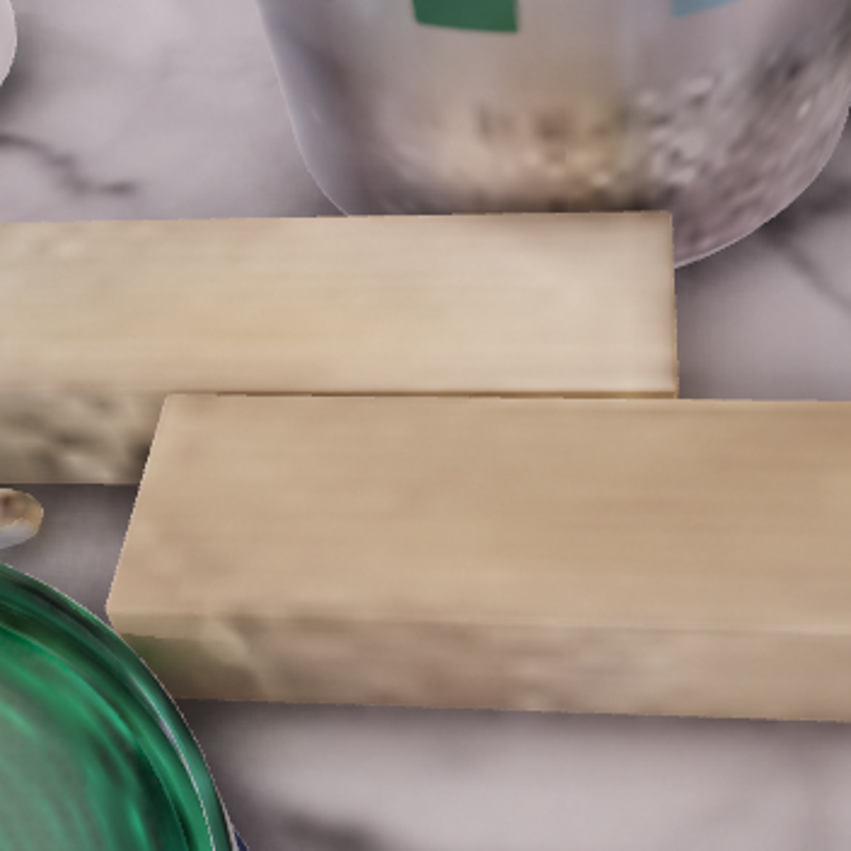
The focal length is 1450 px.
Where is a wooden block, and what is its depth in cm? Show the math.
Position in the image: (513, 586)
Endpoints: (563, 710), (566, 399)
Size in pixels = sqrt((566 - 563)**2 + (710 - 399)**2) = 311 px
Physical size ~ 2.8 cm
Distance from the camera = focal length * physical size / size in pixels = 1450 * 2.8 / 311 = 13.1 cm
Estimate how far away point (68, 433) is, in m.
0.145
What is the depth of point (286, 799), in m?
0.127
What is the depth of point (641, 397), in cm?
13.5
